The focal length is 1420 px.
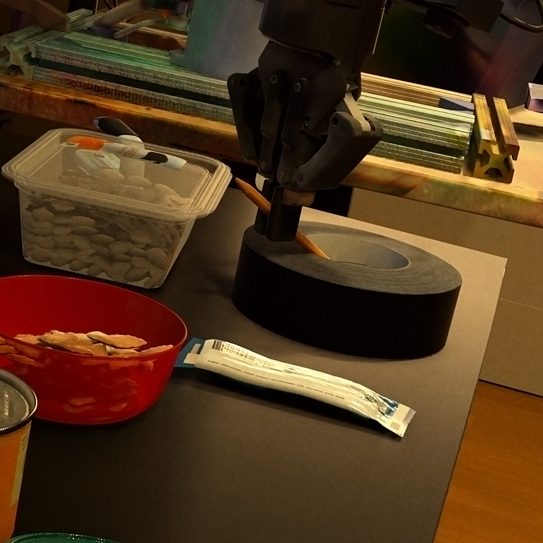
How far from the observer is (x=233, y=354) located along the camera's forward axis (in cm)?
84.0

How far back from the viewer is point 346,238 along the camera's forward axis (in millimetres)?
1028

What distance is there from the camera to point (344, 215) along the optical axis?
2403mm

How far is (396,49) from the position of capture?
5.357ft

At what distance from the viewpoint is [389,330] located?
0.93m

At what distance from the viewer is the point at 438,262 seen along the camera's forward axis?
1.02 m

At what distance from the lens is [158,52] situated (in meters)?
1.46

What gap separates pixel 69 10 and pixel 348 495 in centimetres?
110.8

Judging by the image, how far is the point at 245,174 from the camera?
61.45 inches

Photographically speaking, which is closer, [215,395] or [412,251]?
[215,395]

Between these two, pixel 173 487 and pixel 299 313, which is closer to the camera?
pixel 173 487

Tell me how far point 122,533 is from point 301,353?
0.969 ft

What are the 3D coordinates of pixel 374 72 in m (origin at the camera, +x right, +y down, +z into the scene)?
(0.119, -0.232, 1.650)

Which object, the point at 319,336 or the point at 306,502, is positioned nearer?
the point at 306,502

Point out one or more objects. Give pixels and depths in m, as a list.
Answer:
- tape roll [283,286]: 0.934 m
- white blue snack wrapper [229,365]: 0.827 m
- pencil [255,195]: 0.911 m
- clear plastic container [113,218]: 0.955 m

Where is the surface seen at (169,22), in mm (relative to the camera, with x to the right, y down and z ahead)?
(-105, -258, 1465)

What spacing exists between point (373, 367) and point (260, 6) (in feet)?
1.79

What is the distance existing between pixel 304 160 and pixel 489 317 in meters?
0.25
